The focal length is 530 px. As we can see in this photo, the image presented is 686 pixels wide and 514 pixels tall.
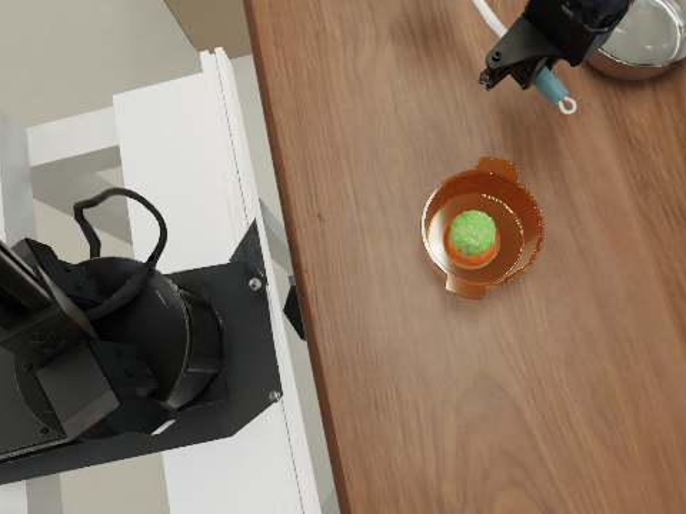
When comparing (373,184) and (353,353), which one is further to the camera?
(373,184)

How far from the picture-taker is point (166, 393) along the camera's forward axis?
295 mm

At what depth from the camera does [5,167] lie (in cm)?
45.7

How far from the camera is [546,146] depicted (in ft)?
1.354

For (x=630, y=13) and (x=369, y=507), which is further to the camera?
(x=630, y=13)

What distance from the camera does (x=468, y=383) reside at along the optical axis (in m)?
0.381

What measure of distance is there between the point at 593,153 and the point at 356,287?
212 mm

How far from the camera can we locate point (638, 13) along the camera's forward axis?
428 mm

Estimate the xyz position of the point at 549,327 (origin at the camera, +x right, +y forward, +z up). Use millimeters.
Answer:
(151, 383, -52)

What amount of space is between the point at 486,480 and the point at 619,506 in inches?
3.52

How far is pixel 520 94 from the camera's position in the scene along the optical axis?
0.424 m

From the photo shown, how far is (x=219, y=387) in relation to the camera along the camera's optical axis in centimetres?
36.8

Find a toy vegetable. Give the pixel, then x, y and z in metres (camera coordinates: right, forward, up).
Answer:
(476, 236), at (0.090, 0.354, 0.014)

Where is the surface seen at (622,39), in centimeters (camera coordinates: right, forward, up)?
(22.7, 42.4, 17.7)

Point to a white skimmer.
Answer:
(545, 83)

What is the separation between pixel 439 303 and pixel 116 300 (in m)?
0.220

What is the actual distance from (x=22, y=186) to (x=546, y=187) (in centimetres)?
44.1

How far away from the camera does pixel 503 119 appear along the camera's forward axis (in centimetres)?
42.2
